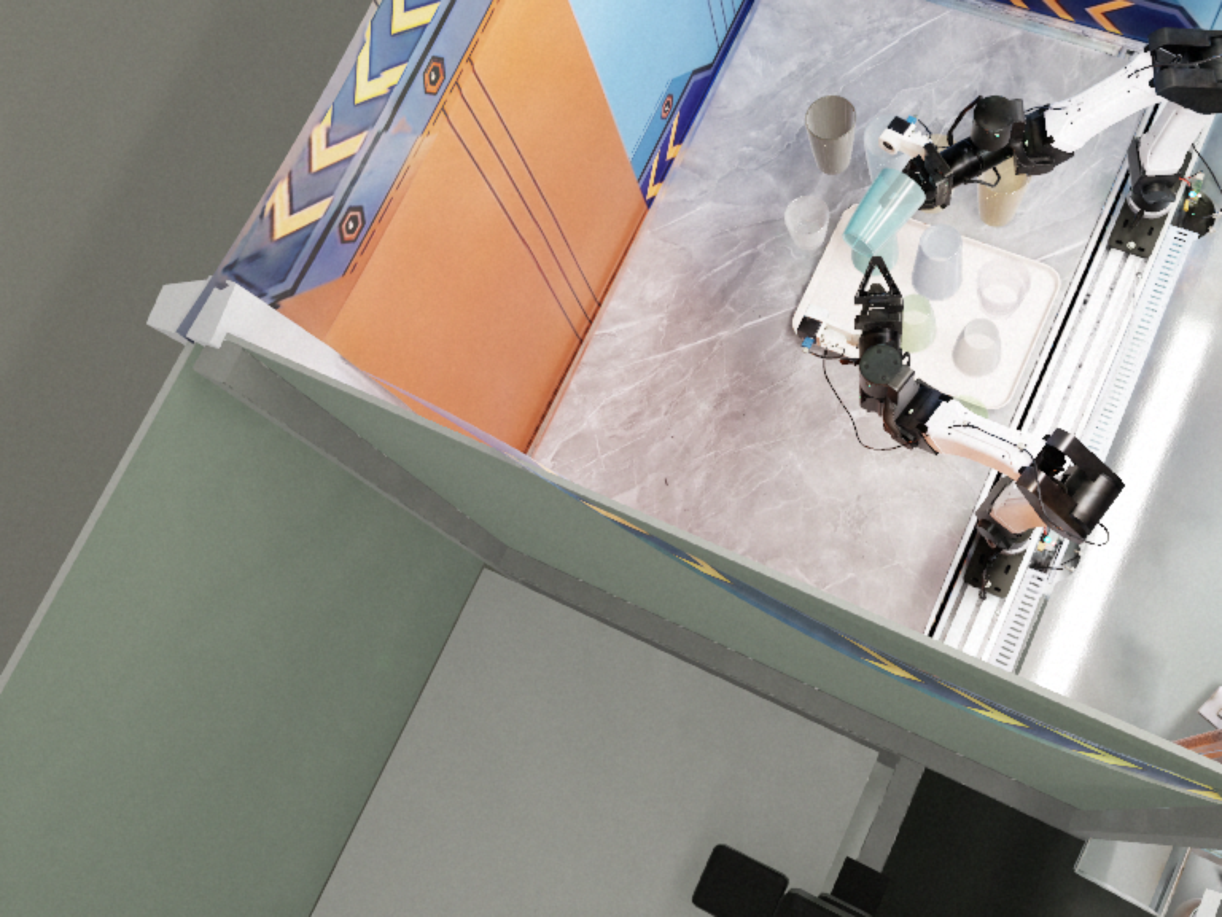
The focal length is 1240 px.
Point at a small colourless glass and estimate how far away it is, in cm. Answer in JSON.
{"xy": [810, 215], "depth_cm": 213.5}
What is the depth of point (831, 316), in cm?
209.9
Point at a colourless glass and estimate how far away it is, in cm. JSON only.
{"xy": [971, 346], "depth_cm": 193.6}
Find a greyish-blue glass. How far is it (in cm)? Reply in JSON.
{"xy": [939, 247], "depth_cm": 194.7}
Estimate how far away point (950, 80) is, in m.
2.179
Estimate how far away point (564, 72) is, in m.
1.749
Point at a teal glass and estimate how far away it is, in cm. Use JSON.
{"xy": [875, 210], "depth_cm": 180.7}
